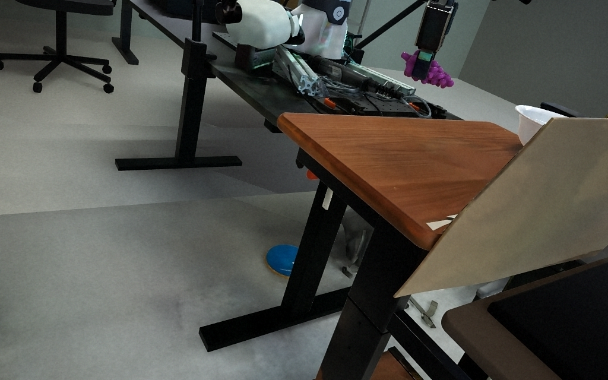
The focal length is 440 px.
the grey cable at 354,92 vs the thin beige panel at 497,227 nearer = thin beige panel
the spot at 248,21 depth value (millimeters) = 945
the spot at 136,3 depth value (millimeters) = 1461
